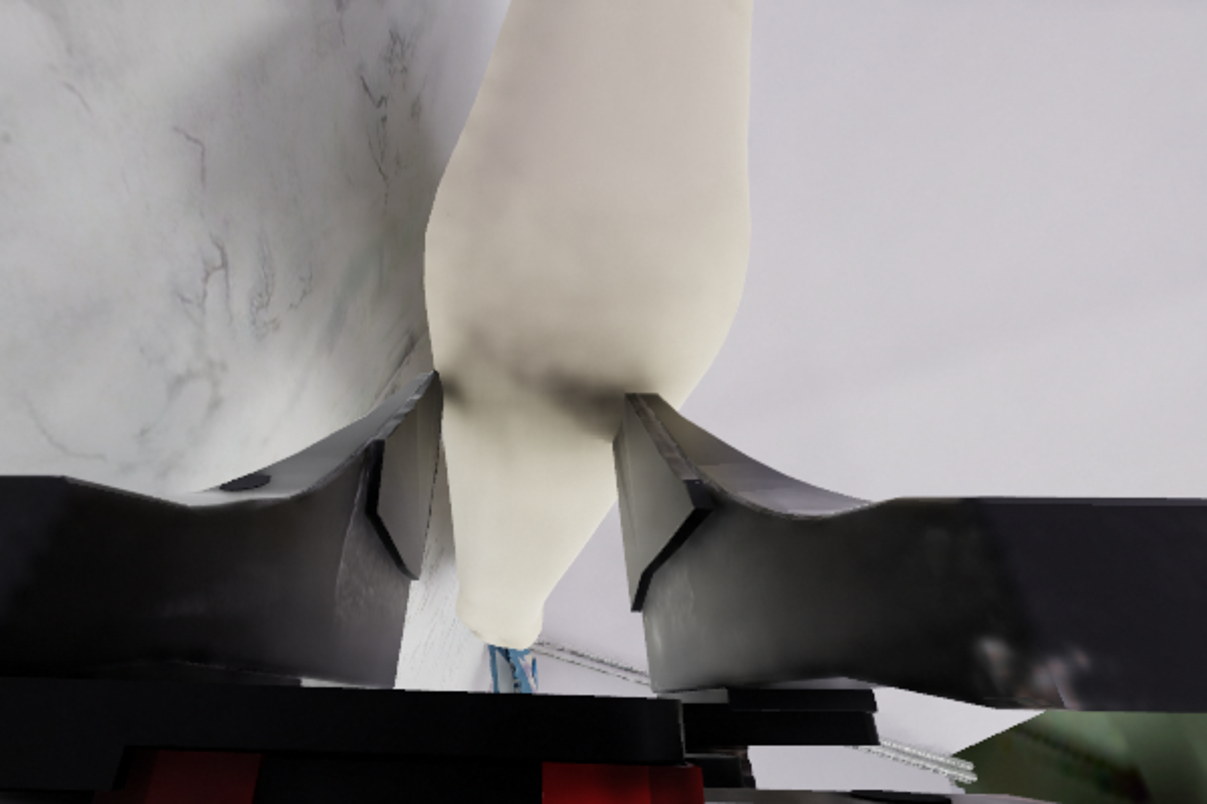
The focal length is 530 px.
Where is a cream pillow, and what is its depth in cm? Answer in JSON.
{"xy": [643, 103], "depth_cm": 11.5}
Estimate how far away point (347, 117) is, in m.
0.216
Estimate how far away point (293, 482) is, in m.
0.076
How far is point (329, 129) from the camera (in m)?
0.206
